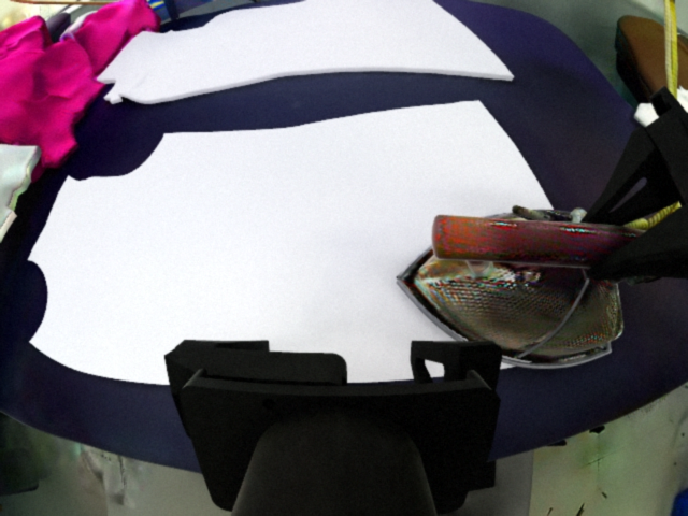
What's the distance to point (329,65) from the camera position? Reply in plain English.
Answer:
I'd estimate 0.349 m.
Tell me the distance between the camera and point (404,219). Reply in plain English.
Answer:
Looks like 0.268 m.
I want to know how far point (98,190) is from the camera. Reply in plain English.
Answer:
About 0.297 m from the camera.
between point (348,393) and point (295,328) which is further from camera
Reply in plain English.
Answer:
Point (295,328), it's more distant.
What's the camera depth reading for point (302,459)? Reply in plain English.
Answer:
It's about 0.064 m away.
Depth reading at point (597,309)? Reply in plain English.
Answer:
Point (597,309) sits about 0.180 m away.
